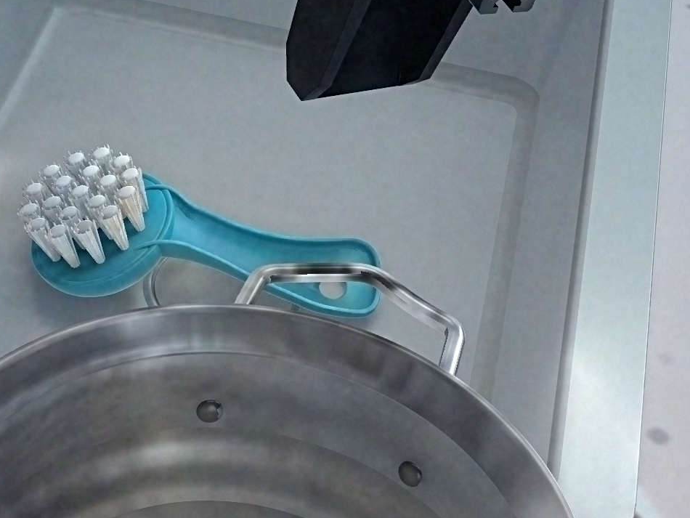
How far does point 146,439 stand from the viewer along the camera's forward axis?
0.924ft

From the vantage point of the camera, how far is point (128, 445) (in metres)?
0.281

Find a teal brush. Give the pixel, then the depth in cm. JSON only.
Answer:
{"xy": [128, 233], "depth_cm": 42.8}

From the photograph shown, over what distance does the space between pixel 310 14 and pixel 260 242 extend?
6.27 inches

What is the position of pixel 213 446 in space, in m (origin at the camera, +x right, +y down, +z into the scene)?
(-0.021, 0.030, 0.285)

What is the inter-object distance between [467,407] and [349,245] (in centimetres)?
19.1

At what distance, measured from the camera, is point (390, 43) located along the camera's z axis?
0.304m

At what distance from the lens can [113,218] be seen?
1.360ft

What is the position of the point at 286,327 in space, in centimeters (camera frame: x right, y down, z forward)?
(-0.9, 1.1, 27.2)

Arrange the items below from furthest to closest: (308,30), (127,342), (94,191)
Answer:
1. (94,191)
2. (308,30)
3. (127,342)

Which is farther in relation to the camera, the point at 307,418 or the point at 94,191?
the point at 94,191

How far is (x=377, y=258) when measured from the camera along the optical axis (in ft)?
1.473

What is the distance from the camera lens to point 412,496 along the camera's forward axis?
27.9 centimetres

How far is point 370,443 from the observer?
0.278 meters

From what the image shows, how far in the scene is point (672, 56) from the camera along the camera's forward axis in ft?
1.391

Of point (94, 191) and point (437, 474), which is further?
point (94, 191)

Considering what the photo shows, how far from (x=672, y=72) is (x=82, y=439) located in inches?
7.90

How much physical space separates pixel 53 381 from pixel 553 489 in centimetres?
7.5
